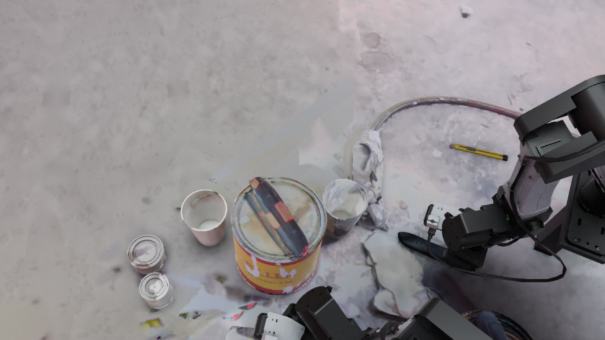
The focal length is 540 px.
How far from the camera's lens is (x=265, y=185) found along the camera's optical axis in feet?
3.158

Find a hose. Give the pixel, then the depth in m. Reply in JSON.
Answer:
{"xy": [383, 120], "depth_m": 1.274}

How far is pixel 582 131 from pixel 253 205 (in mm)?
535

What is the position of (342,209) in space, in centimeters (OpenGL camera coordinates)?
(8.8, -8.7, -116.8)

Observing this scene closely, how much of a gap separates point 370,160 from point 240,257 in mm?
372

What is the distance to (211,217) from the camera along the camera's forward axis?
44.73 inches

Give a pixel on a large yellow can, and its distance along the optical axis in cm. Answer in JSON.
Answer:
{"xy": [259, 281], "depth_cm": 102.3}

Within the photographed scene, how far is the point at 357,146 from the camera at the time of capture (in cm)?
120.5

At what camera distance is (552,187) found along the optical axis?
0.763m

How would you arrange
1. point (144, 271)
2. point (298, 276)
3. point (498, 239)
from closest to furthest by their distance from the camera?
point (498, 239) < point (298, 276) < point (144, 271)

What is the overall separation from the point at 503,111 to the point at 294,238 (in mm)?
688

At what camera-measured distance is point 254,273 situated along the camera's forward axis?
3.256 ft

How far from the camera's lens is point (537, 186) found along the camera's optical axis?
0.743 metres

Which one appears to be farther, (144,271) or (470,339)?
(144,271)

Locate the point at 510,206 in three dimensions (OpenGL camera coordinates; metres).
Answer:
(0.328, -0.057, -0.845)

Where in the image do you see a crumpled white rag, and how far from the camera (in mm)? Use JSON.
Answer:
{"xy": [364, 176], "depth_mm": 1174}

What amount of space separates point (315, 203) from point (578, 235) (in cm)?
45.9

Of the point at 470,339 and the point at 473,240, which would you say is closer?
the point at 470,339

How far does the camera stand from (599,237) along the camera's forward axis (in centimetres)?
92.8

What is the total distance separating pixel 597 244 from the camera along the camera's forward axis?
3.022ft

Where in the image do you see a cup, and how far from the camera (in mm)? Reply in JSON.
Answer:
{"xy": [202, 216], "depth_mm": 1126}

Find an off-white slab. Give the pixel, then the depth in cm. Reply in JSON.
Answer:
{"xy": [393, 281], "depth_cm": 107.3}
